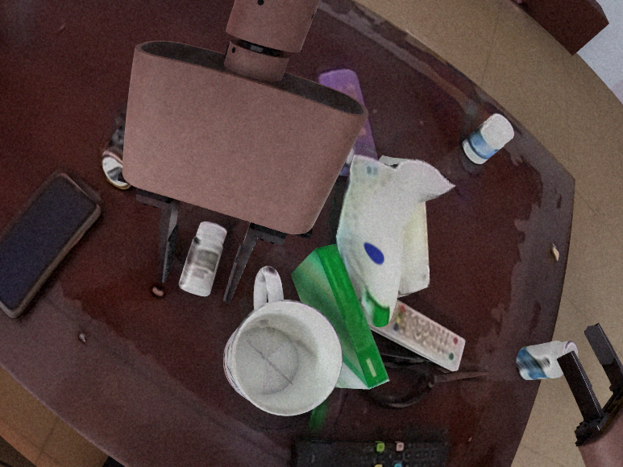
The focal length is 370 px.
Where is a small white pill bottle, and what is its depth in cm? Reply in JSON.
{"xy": [197, 257], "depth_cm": 32.3}
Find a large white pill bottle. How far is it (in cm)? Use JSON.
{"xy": [536, 365], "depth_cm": 39.3}
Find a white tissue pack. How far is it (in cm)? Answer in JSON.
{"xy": [375, 237], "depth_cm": 34.8}
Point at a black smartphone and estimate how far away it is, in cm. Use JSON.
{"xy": [23, 251], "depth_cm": 29.9}
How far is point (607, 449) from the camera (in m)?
0.263
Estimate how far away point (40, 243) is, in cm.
30.6
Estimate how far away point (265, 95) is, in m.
0.190
